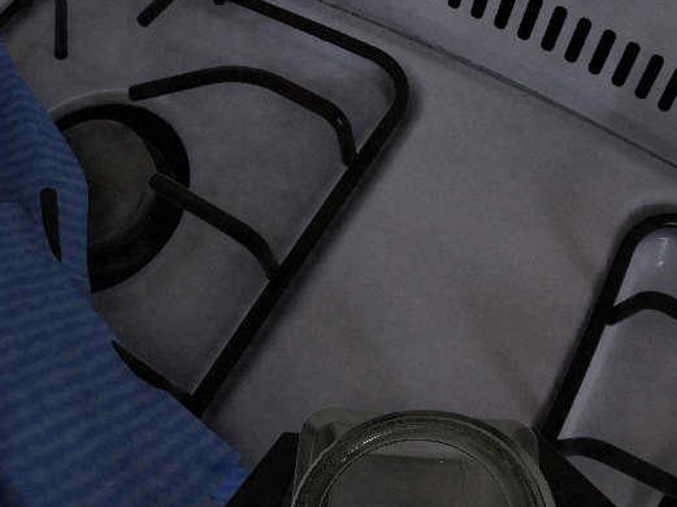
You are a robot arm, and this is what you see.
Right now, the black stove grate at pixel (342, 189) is 12.7cm from the gripper tips.
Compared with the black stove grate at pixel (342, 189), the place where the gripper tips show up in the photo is lower.
